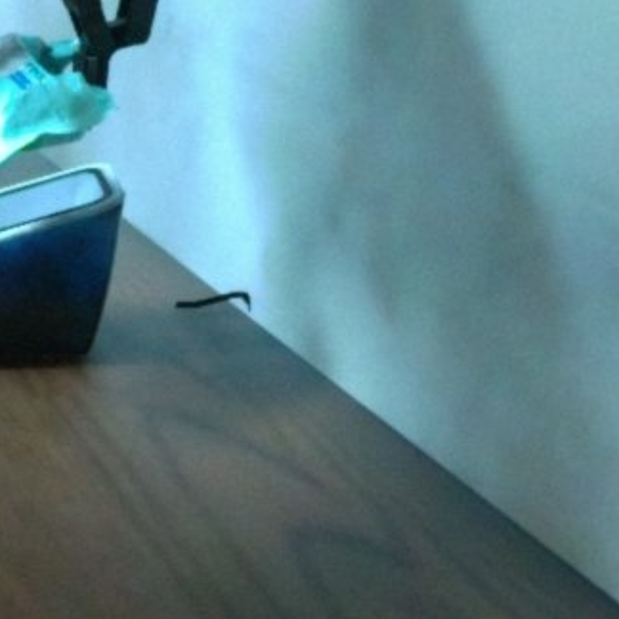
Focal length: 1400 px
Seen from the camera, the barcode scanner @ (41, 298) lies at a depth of 730 mm.
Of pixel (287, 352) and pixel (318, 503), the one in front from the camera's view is pixel (318, 503).
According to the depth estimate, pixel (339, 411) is 730 mm from the camera.
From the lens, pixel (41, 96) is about 645 mm away.
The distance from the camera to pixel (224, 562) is 574 mm.
